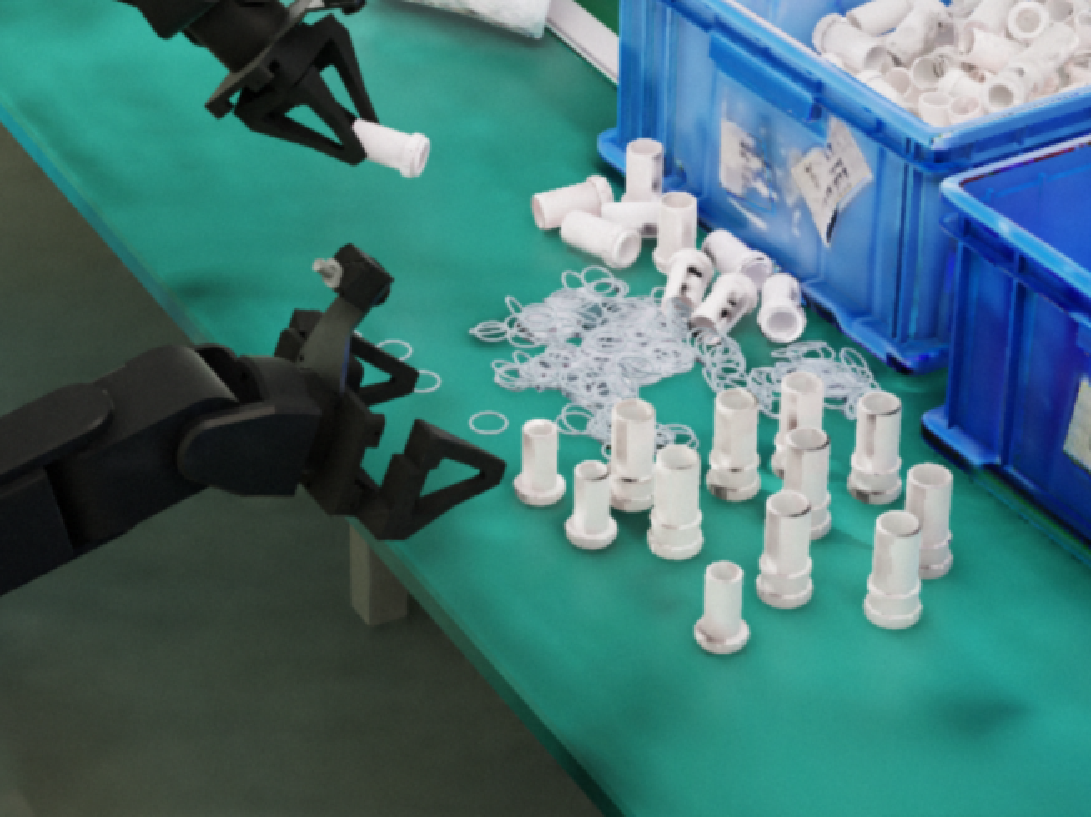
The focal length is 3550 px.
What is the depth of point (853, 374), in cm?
220.8
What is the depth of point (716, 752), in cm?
191.1
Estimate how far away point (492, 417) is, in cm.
219.7
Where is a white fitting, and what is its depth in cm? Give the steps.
Pixel: (382, 142)
Edges: (360, 142), (426, 158)
Size in the image = sqrt((426 - 360)^2 + (158 - 142)^2) = 68 px
True size: about 4.7 cm
Depth = focal length * true size / size in the image = 3550 * 4.7 / 68 = 245.4 cm
